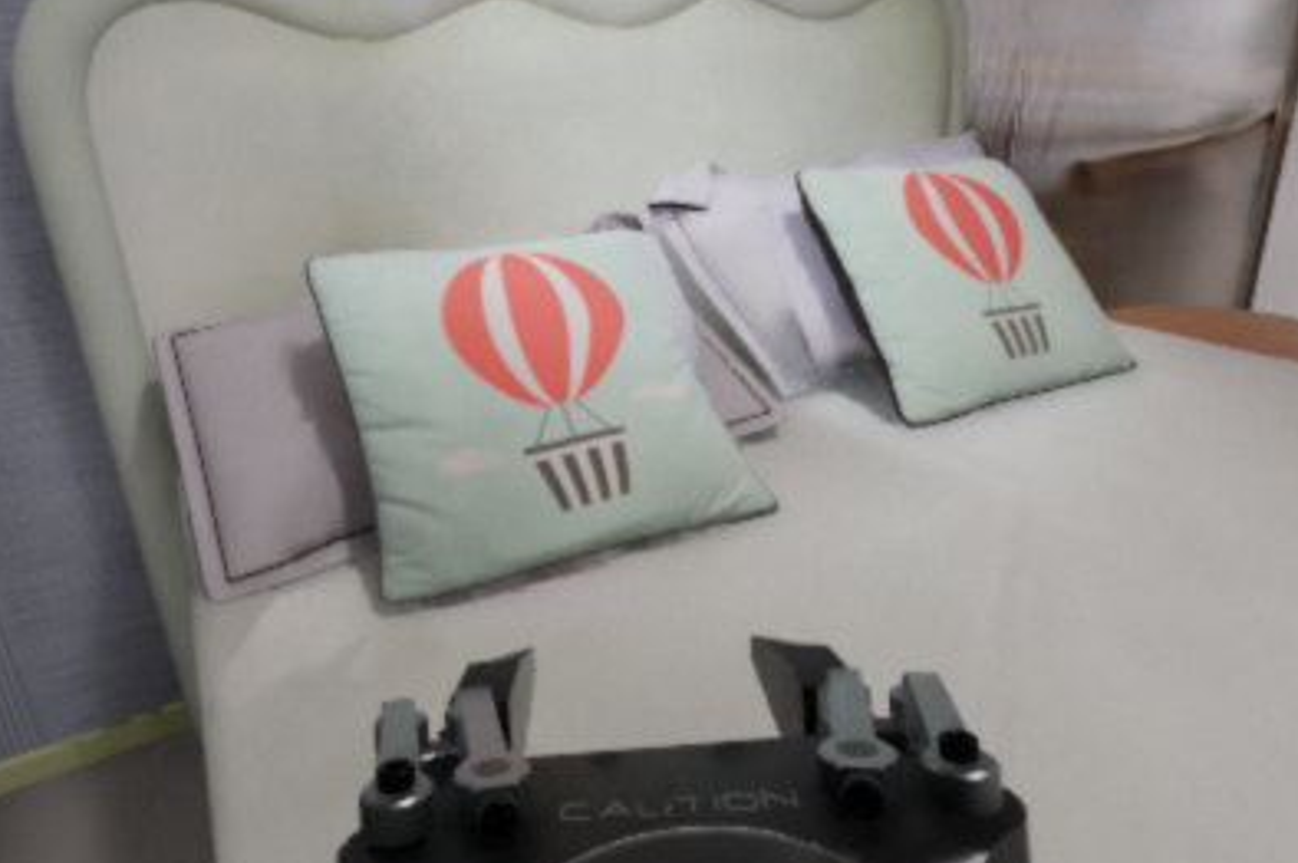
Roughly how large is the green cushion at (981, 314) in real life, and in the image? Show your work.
Real size ≈ 37.5 cm
Opposite edges: (916, 168), (1019, 398)
Apparent size = √((1019 − 916)² + (398 − 168)²) = 252 px
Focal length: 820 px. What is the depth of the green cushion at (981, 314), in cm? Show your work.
Depth = focal length × real size ÷ apparent size = 820 × 37.5 ÷ 252 = 122.0 cm
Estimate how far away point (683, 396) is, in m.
0.910
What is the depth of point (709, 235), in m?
1.295
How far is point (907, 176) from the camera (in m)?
1.234
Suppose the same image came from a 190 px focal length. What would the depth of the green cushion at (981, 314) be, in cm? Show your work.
Depth = focal length × real size ÷ apparent size = 190 × 37.5 ÷ 252 = 28.3 cm
